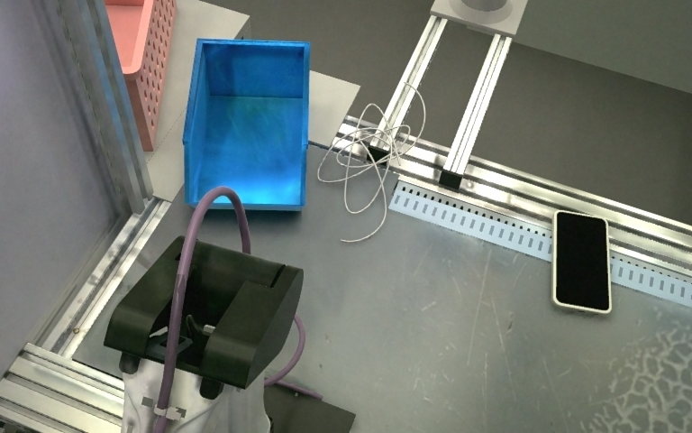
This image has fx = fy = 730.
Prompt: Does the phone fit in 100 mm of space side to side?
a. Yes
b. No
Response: a

